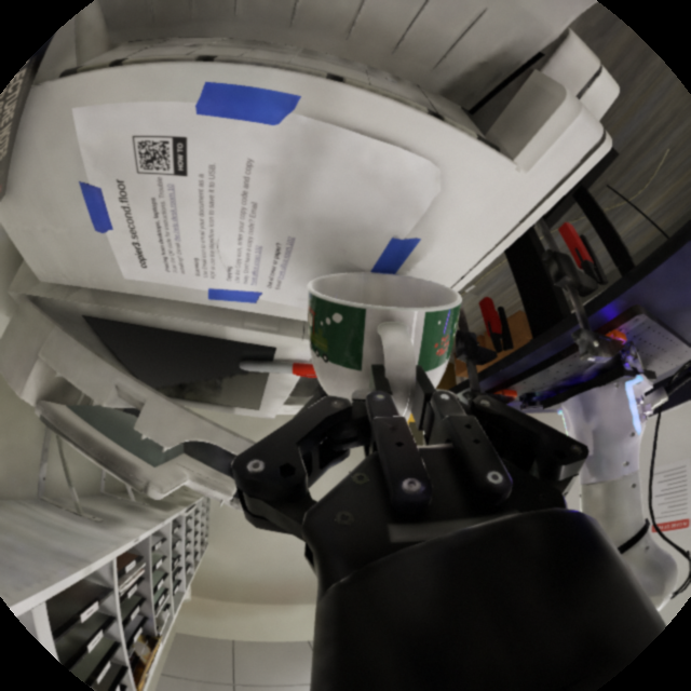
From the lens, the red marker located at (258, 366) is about 43cm away.
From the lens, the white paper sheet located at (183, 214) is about 20cm away.
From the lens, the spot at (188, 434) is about 29cm away.
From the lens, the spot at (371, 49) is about 15cm away.
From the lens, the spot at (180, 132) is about 14cm away.
